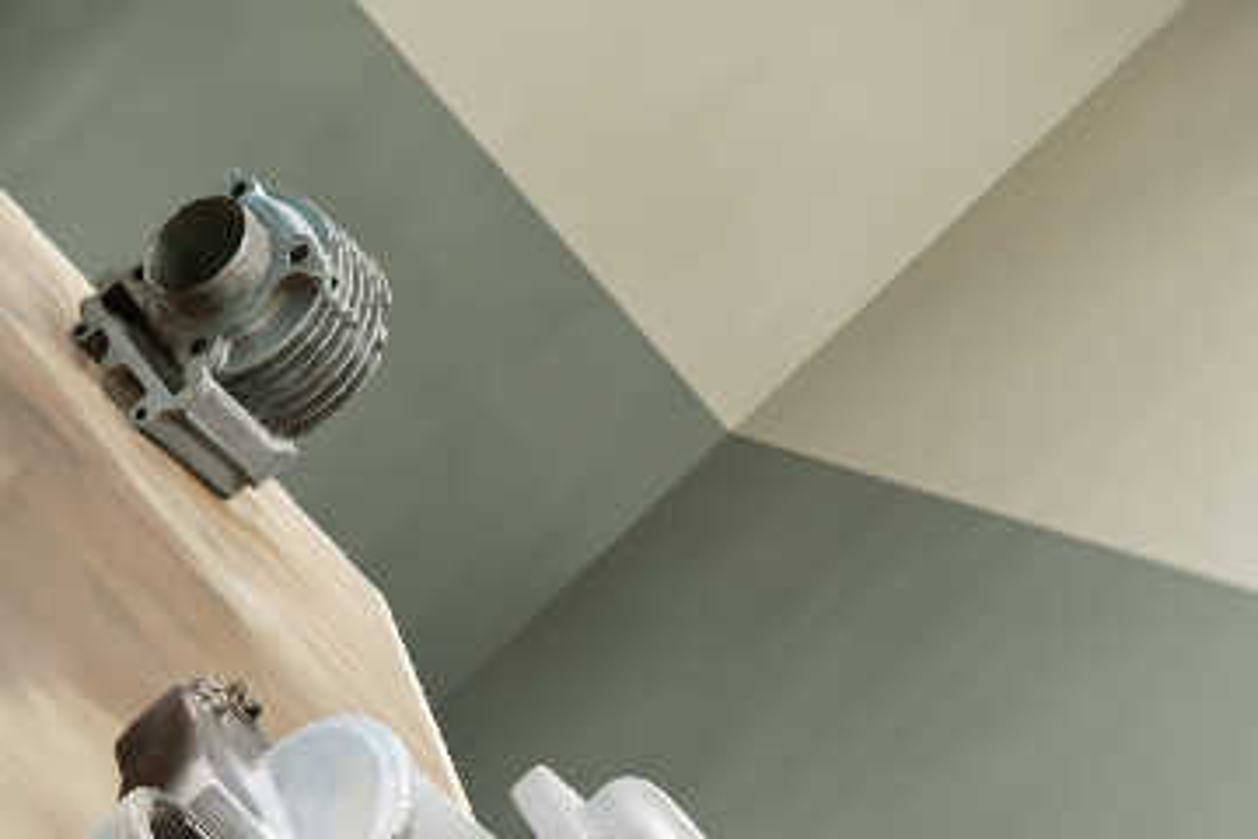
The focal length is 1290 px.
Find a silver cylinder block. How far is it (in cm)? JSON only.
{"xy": [228, 291], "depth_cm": 58.0}
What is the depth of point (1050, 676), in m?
1.277
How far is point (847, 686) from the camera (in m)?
1.513
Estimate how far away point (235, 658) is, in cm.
40.5
